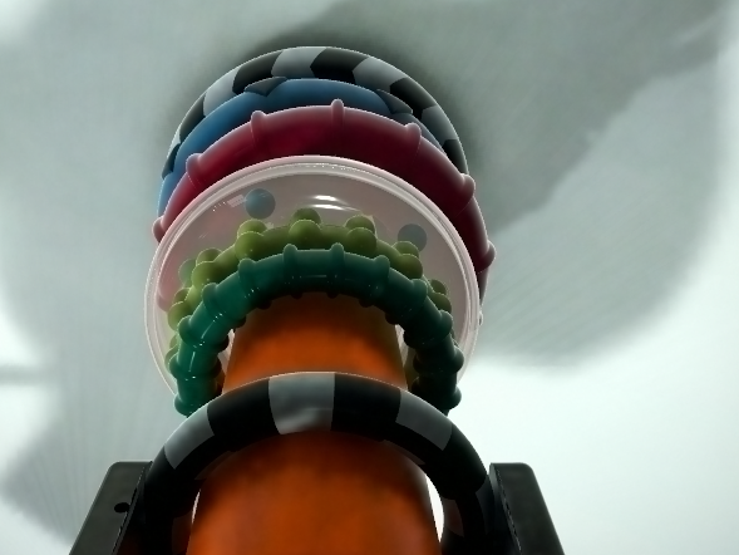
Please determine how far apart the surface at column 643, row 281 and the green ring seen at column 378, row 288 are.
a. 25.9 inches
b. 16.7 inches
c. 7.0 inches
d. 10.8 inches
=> c
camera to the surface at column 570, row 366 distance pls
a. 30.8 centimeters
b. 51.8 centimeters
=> a
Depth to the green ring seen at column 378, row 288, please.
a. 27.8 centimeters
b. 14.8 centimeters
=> b
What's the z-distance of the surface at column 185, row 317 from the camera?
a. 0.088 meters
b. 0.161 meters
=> b
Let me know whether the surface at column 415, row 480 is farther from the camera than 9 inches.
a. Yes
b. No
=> b
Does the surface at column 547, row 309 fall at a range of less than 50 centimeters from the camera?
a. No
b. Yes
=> b
